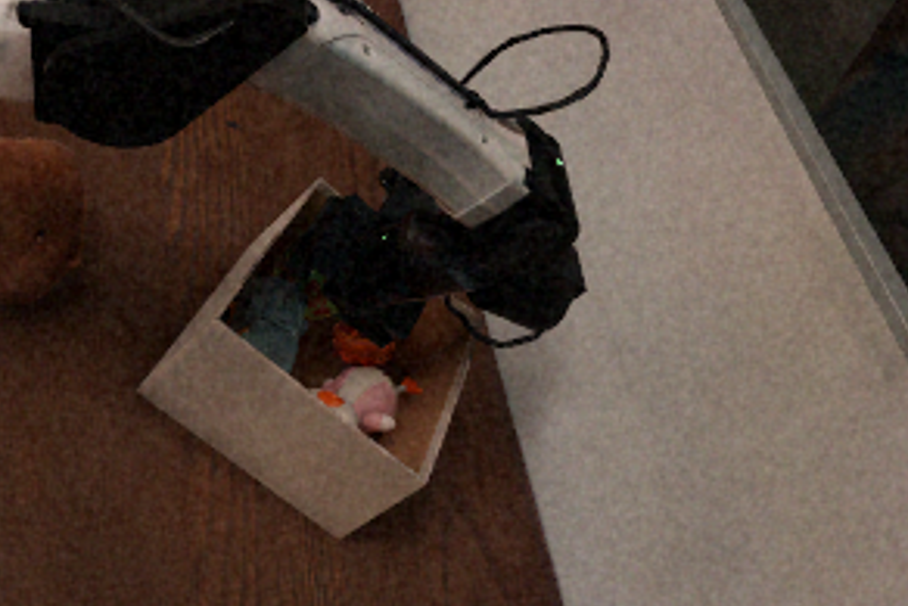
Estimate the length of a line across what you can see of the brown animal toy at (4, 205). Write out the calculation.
Real size ≈ 10.6 cm
Opposite edges: (4, 136), (4, 303)
Size in pixels = 303 - 136 = 167 px
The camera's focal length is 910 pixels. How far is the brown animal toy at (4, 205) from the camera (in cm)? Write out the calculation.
Depth = focal length × real size / size in pixels = 910 × 10.6 / 167 = 57.8 cm
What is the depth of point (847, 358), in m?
0.695
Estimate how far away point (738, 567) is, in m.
0.712
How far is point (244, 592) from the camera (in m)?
0.600
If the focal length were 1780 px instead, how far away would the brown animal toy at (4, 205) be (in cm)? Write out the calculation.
Depth = focal length × real size / size in pixels = 1780 × 10.6 / 167 = 113.0 cm
